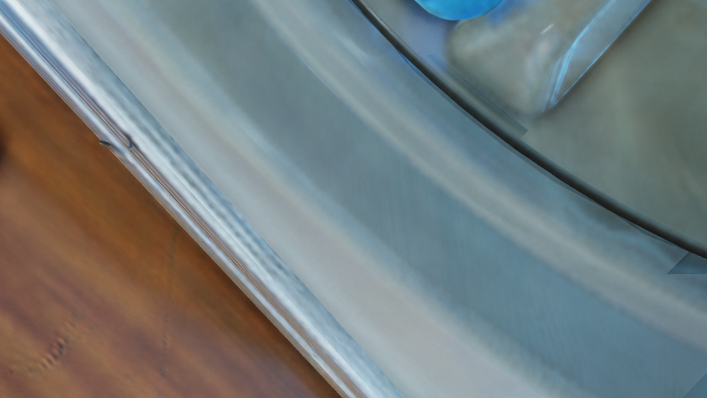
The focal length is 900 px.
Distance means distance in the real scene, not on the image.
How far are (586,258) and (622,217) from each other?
1.2cm

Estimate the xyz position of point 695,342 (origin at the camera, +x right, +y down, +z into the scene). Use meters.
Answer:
(0.076, 0.032, 0.201)

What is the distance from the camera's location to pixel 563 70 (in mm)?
213

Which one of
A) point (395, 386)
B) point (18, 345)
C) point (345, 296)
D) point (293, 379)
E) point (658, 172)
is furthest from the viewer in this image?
point (293, 379)

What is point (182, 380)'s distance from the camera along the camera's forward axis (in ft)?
1.027

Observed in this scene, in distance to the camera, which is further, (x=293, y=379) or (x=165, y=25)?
(x=293, y=379)

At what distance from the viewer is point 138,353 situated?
304 mm

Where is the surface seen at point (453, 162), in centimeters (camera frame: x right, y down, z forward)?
(2.4, -0.9, 21.9)

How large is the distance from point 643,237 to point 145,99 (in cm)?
13.6

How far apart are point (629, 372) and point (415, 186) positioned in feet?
0.221

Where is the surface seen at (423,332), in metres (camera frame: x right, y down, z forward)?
(0.018, 0.035, 0.237)

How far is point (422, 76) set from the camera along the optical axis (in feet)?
0.721

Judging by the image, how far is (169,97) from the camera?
0.233 metres

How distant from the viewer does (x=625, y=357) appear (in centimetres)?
20.6

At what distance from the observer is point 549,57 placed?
0.207 metres

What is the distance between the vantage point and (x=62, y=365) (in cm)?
29.1

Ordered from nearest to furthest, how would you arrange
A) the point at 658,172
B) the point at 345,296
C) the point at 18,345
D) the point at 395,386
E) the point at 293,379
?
the point at 658,172 < the point at 345,296 < the point at 18,345 < the point at 395,386 < the point at 293,379

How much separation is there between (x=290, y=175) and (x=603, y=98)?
0.080 m

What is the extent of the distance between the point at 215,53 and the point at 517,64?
0.073 m

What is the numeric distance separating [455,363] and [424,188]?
0.048 m

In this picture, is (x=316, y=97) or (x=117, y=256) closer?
(x=316, y=97)

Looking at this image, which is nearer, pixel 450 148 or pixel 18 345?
pixel 450 148

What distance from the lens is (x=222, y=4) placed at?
0.219 m
